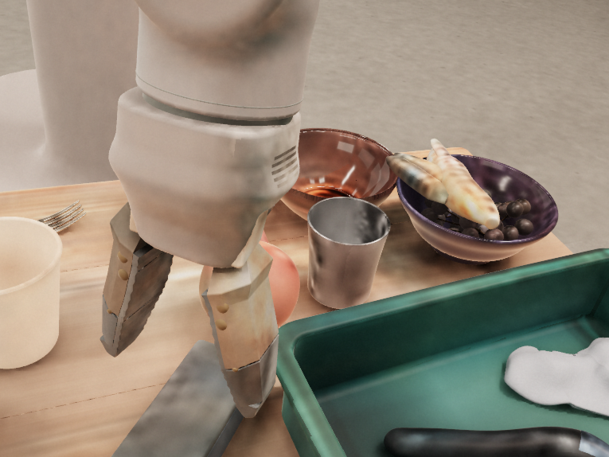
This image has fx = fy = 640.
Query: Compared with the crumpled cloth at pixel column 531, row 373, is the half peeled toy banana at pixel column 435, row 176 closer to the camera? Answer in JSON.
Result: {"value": false}
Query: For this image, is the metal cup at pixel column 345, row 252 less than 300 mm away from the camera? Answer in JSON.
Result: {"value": false}
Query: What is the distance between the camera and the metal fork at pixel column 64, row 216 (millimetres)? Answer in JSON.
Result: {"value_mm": 647}
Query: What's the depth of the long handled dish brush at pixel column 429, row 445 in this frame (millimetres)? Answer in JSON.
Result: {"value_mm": 442}
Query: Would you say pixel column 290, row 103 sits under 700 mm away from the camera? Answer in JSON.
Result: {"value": true}
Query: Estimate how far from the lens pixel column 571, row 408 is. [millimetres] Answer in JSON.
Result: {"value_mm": 503}
